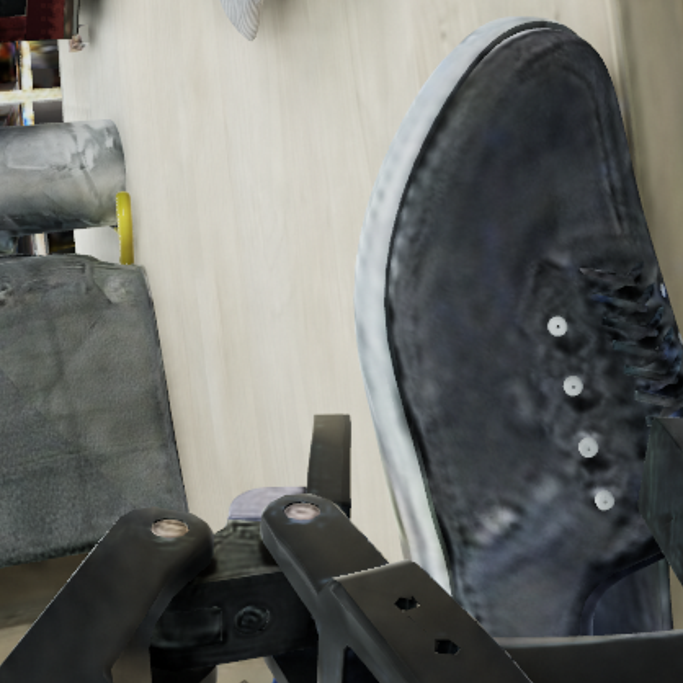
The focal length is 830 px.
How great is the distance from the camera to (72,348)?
0.660 metres

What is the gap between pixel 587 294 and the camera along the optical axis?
0.696 ft

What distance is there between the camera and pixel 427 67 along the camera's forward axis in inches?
12.62

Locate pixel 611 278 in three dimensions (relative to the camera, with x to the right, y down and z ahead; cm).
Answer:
(7.2, -1.6, 21.5)

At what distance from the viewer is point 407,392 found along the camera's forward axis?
8.84 inches

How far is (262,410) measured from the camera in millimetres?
524

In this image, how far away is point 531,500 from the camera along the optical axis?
0.697ft

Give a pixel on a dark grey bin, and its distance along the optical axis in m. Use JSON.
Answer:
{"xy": [2, 441], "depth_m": 0.626}

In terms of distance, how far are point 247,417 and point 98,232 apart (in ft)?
1.250

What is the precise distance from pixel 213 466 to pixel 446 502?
1.376ft

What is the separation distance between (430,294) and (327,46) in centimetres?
21.8

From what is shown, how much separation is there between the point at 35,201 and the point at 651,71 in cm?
57.1

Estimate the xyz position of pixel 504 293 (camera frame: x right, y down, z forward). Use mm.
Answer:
(41, -12, 208)

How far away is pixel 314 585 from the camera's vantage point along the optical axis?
9.8cm

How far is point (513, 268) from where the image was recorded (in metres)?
0.208
